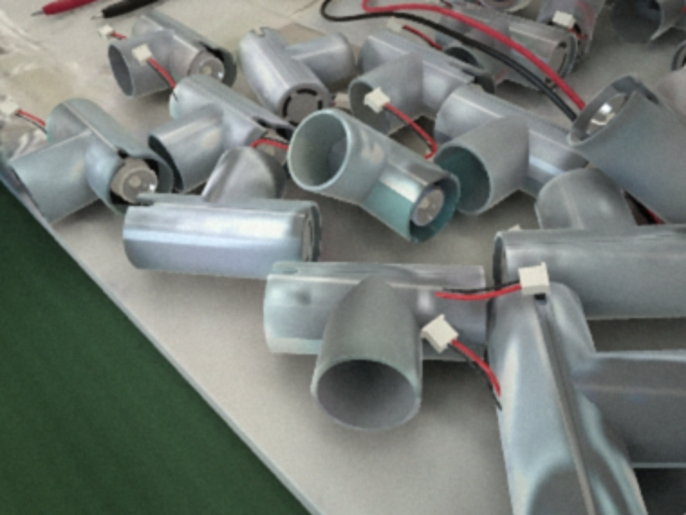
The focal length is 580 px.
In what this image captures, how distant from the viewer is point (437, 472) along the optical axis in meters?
0.180

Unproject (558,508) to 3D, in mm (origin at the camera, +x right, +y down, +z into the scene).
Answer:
(52, 60, 140)

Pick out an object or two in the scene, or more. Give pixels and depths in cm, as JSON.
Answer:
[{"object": "grey housing", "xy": [85, 170], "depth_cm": 26.5}]

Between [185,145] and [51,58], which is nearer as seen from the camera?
[185,145]

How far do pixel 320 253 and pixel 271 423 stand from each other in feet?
0.259

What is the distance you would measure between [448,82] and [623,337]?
14.3 centimetres

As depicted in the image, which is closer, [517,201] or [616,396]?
[616,396]

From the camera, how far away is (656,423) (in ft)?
0.505

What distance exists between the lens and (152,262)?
0.759 ft

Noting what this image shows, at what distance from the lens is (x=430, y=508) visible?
0.567 ft

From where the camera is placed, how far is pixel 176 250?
0.225 meters

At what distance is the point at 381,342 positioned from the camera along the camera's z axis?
168 millimetres

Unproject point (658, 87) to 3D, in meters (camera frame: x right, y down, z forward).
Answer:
(0.125, -0.067, 0.225)

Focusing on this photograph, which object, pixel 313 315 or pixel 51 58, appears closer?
pixel 313 315

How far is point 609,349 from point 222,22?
0.348m

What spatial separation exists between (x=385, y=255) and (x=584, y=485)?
12.4 cm

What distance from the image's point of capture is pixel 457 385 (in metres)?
0.199

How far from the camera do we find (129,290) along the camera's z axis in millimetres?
244
